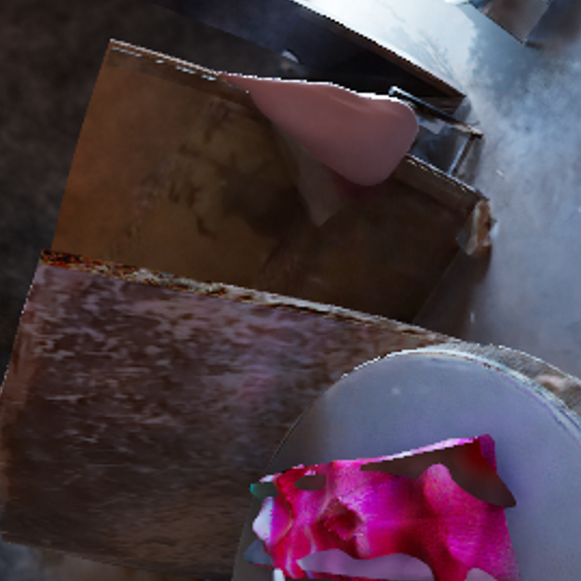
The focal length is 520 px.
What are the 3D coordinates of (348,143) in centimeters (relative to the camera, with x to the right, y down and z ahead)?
(14.2, -36.0, 122.2)

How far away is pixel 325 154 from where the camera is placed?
4.136 ft

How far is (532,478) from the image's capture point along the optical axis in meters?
0.185

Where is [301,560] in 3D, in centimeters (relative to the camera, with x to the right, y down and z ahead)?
(0.7, 16.1, 27.8)

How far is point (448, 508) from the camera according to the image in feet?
0.657

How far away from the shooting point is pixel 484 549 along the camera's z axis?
0.183 meters

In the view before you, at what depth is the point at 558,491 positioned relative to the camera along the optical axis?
0.563ft

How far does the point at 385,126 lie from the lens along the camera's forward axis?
47.29 inches

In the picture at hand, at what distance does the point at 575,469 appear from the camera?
0.169 m

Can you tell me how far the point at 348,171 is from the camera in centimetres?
129.9

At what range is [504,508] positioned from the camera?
7.52 inches

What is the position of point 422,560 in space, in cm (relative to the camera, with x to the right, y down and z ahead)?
(6.1, 12.1, 20.6)

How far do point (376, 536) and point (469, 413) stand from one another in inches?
2.99
